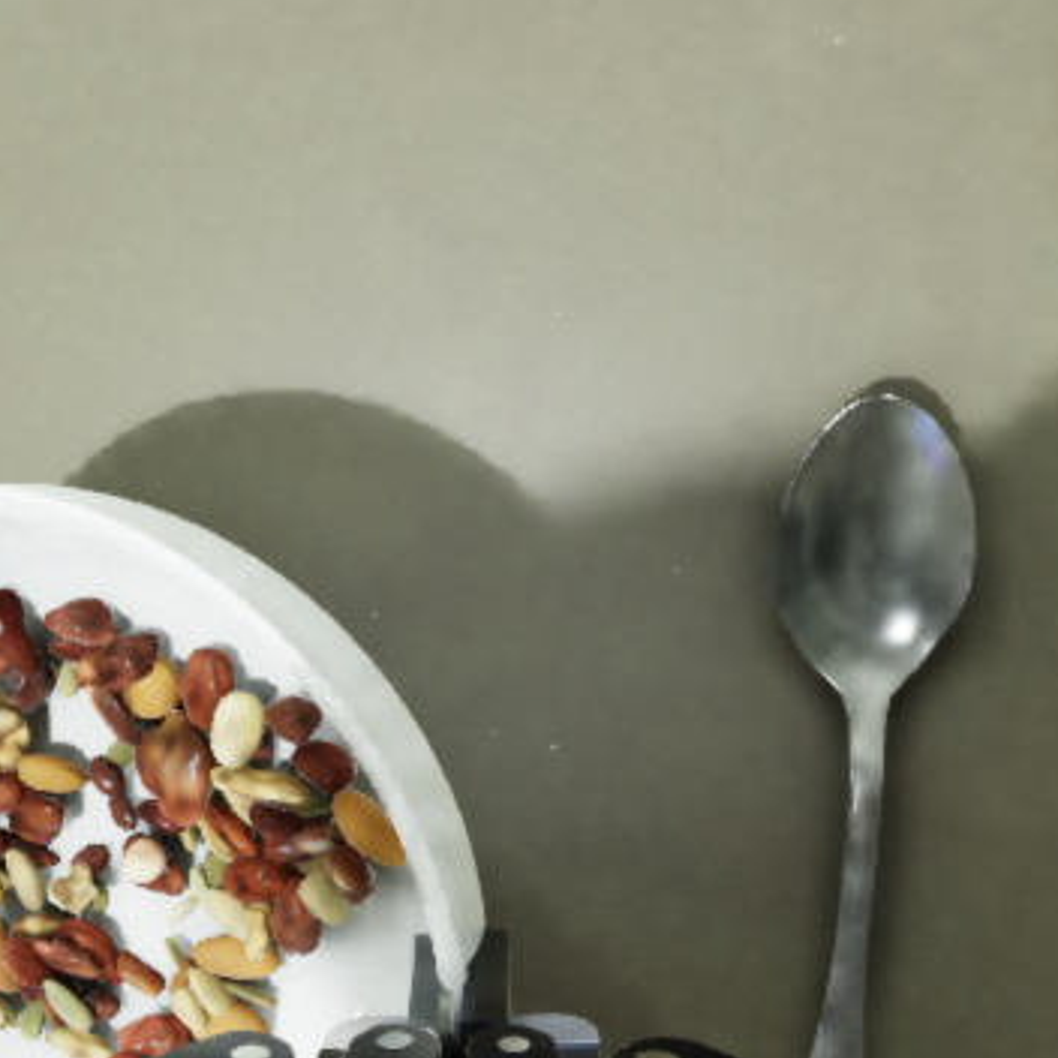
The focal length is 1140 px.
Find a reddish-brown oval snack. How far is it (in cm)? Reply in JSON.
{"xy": [202, 671], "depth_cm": 20.6}
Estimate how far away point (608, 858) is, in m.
0.237
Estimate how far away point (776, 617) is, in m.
0.231
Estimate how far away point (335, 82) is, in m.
0.256
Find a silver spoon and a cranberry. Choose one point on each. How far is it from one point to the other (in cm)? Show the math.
Silver spoon: at (900, 479), depth: about 21.4 cm
Cranberry: at (290, 713), depth: about 19.9 cm
Difference in the image plane: about 12.5 cm
Depth difference = 21.4 - 19.9 = 1.5 cm
Total distance = sqrt(difference in the image plane^2 + depth difference^2) = sqrt(12.5^2 + 1.5^2) = 12.6 cm
